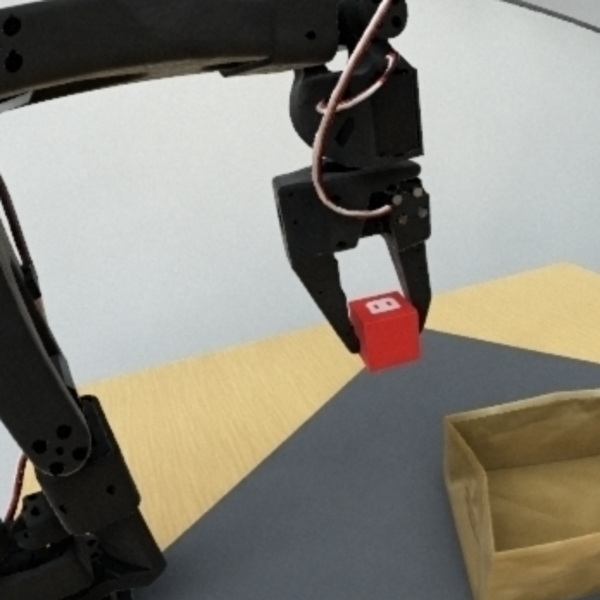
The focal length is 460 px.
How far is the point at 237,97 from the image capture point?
1.875ft

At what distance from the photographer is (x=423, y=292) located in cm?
23.4

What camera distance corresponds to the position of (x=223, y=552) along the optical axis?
22.4 cm

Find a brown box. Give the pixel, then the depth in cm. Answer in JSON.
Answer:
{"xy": [528, 506], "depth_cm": 22.1}

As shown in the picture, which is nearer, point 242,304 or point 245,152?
point 245,152

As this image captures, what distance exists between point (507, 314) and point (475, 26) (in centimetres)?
51.9

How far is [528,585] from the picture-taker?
0.153 m

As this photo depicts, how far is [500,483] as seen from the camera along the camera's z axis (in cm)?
24.1

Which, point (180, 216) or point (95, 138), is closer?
point (95, 138)

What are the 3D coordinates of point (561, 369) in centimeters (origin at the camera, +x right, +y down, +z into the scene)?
(21.8, 6.1, 34.4)

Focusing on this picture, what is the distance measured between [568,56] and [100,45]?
957mm

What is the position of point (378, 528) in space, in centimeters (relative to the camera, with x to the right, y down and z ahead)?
(3.7, 12.4, 22.9)

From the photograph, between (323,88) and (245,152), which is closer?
(323,88)

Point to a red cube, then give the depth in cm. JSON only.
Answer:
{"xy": [378, 325], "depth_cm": 22.8}

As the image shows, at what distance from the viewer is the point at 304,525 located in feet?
0.781

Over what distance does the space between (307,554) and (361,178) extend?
0.613 feet

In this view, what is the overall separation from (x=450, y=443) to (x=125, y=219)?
1.618ft

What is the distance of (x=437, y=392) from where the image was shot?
0.342 metres

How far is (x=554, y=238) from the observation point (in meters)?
0.886
